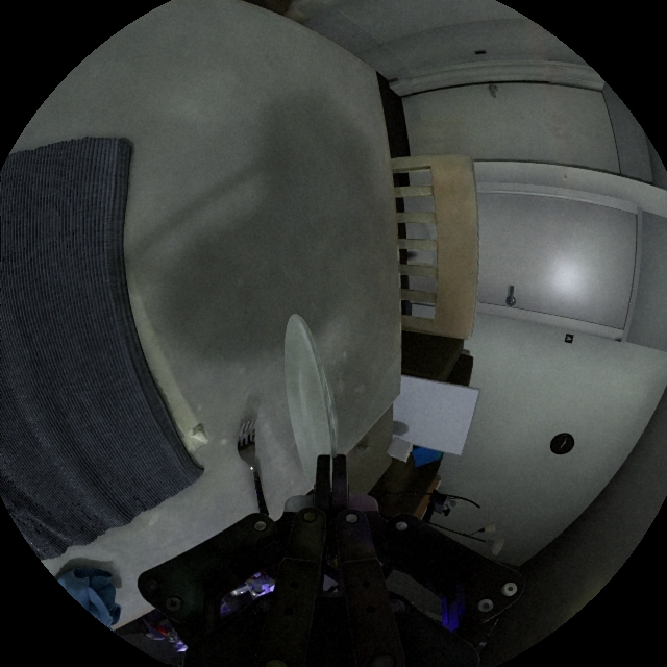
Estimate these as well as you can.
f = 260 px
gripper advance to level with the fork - 12.0 centimeters
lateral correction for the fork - Left
